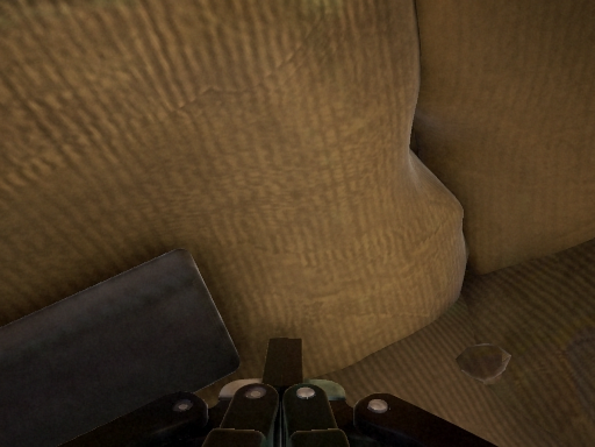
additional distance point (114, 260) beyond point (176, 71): 38 millimeters
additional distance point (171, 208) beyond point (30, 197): 25 millimeters
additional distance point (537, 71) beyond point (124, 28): 58 millimeters
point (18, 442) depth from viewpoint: 141 millimeters
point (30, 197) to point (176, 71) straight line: 50 millimeters
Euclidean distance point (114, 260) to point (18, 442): 61 millimeters
